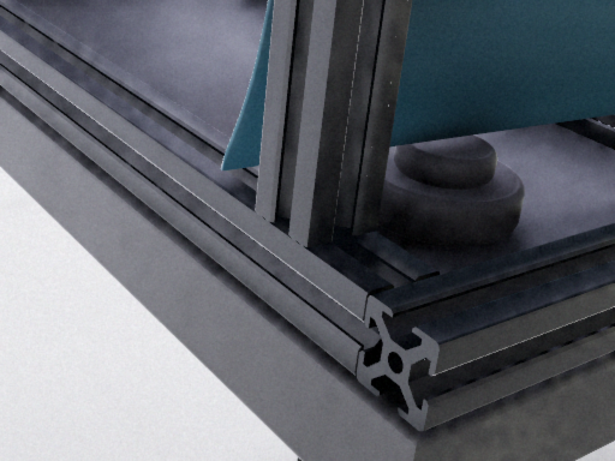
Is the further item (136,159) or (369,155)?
(136,159)

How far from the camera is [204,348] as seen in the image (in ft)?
0.78

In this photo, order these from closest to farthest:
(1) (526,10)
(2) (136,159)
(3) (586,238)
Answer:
(3) (586,238)
(1) (526,10)
(2) (136,159)

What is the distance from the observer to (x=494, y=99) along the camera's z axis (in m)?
0.26

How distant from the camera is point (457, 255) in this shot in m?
0.25

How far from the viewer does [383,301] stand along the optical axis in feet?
0.60

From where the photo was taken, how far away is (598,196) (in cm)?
29.6

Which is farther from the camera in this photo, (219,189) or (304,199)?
(219,189)

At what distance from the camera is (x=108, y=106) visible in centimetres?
26.3

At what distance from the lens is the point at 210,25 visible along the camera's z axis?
0.43 meters

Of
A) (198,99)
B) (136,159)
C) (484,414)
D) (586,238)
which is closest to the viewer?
(484,414)

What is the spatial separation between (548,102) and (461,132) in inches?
1.19

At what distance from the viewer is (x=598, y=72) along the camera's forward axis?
27.7cm

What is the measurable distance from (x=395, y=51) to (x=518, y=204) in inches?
3.20

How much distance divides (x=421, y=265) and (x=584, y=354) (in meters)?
0.04

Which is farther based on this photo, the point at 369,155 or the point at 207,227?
the point at 207,227

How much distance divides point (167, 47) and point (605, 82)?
0.18m

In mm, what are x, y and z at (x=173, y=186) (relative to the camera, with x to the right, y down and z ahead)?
(-35, -11, 251)

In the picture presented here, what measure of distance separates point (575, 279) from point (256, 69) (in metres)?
0.08

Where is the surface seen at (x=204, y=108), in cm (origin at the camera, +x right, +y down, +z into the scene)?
(-3.5, -4.2, 32.9)

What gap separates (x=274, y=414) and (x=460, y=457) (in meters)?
0.05

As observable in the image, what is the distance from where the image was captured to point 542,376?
0.651 feet

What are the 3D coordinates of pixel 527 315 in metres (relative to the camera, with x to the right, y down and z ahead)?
(0.042, 0.016, 0.186)
